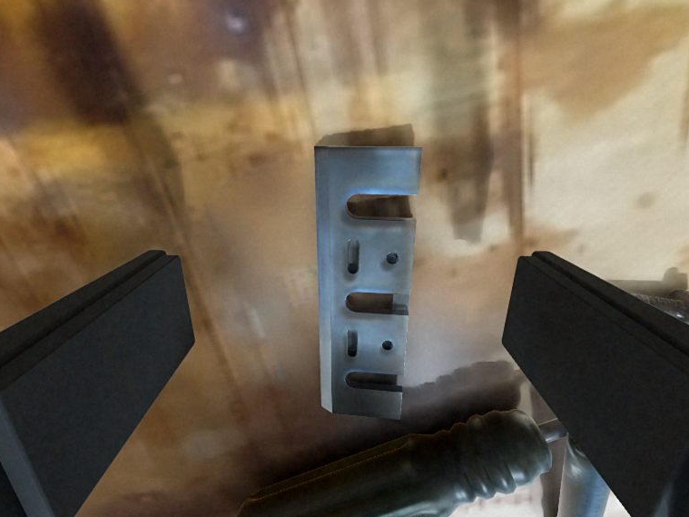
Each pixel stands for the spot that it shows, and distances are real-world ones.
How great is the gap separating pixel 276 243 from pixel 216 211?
0.018 meters

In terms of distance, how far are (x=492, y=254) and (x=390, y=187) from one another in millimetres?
38

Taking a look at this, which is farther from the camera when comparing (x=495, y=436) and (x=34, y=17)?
(x=495, y=436)

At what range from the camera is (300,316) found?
103 mm

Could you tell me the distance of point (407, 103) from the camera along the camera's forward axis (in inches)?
3.23

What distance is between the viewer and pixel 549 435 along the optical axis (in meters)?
0.101

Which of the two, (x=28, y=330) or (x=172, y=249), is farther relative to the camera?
(x=172, y=249)

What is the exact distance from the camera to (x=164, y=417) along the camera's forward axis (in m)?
0.115

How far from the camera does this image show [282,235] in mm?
93

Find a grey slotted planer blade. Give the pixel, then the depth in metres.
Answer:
[347,169], 0.083 metres

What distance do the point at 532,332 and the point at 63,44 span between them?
0.119 m

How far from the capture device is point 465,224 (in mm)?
93

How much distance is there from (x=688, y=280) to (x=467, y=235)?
0.070 m

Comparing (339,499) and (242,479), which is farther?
(242,479)

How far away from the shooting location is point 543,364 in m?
0.063

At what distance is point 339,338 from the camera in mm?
101

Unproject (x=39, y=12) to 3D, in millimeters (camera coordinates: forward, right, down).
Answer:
(74, -67, -54)

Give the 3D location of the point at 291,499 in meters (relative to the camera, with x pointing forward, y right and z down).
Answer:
(0.109, -0.017, 0.078)
